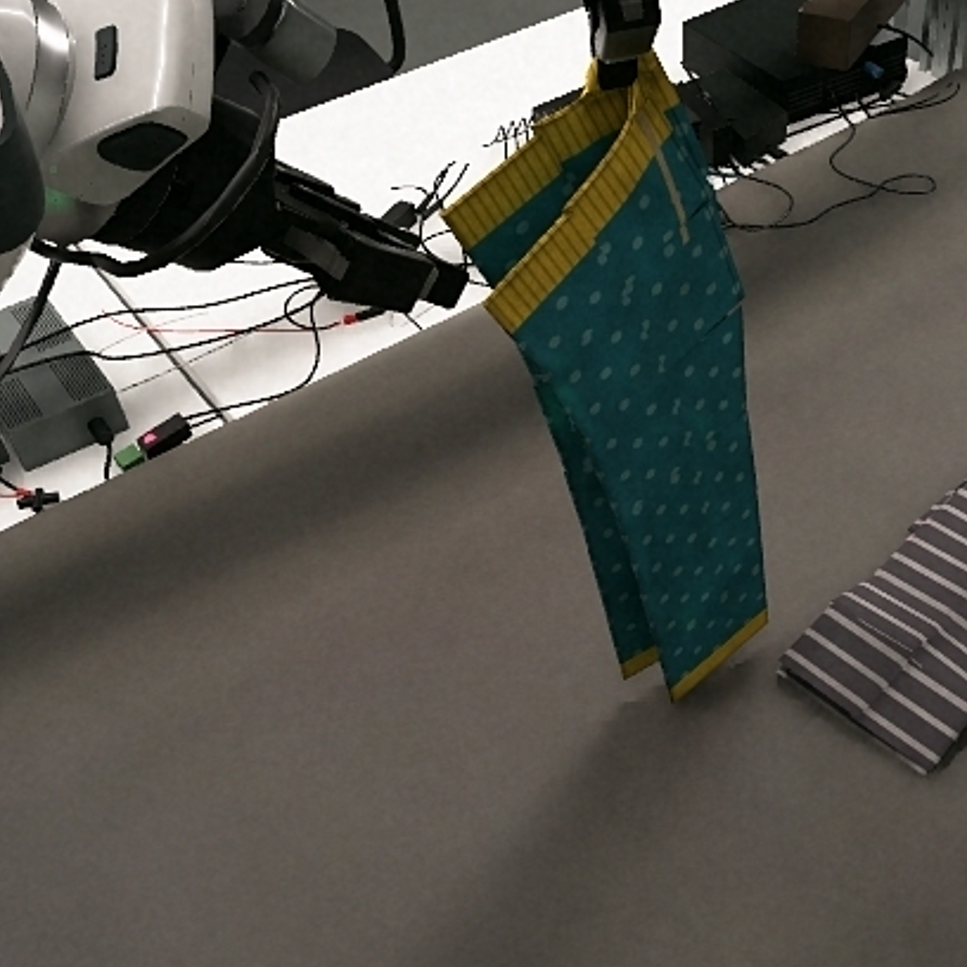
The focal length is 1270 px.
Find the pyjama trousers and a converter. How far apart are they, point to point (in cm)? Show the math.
Pyjama trousers: pixel (584, 299), depth: about 75.0 cm
Converter: pixel (129, 458), depth: about 135.1 cm
Offset in the image plane: about 49.7 cm
Depth offset = 135.1 - 75.0 = 60.1 cm
Total distance = sqrt(offset in the image plane^2 + depth offset^2) = sqrt(49.7^2 + 60.1^2) = 78.0 cm
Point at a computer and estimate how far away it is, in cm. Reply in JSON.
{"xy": [764, 34], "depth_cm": 188.4}
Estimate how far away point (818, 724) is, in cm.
105.2
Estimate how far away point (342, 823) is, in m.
1.012
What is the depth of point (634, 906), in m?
0.943
